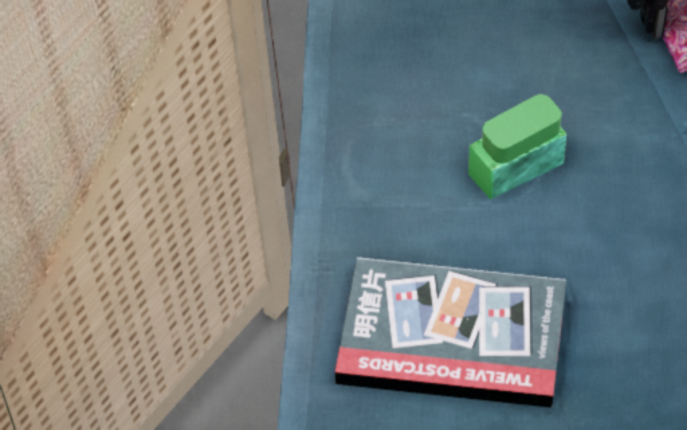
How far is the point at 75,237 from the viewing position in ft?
6.16

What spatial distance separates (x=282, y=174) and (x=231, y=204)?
7.6 centimetres

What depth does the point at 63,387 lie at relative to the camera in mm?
2004

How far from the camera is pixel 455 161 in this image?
1547mm

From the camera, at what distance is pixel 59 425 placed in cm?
203.7

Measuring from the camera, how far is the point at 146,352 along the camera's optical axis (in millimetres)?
2121

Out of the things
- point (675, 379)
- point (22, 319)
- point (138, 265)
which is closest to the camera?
point (675, 379)

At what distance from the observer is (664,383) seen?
4.717 feet

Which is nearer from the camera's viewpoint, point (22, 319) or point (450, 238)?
point (450, 238)

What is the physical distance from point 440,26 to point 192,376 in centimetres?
73.3

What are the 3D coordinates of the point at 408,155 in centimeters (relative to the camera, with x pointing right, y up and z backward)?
(4.8, 4.4, -155.1)

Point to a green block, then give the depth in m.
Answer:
(509, 155), 1.495 m

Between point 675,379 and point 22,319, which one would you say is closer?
point 675,379

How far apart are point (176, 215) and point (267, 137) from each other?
0.14 meters

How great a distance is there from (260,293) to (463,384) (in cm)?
87.6

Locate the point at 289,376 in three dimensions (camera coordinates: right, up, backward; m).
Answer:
(-0.037, -0.111, -1.446)

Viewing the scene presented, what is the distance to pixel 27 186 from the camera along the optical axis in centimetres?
176.7

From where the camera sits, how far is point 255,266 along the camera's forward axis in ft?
7.36
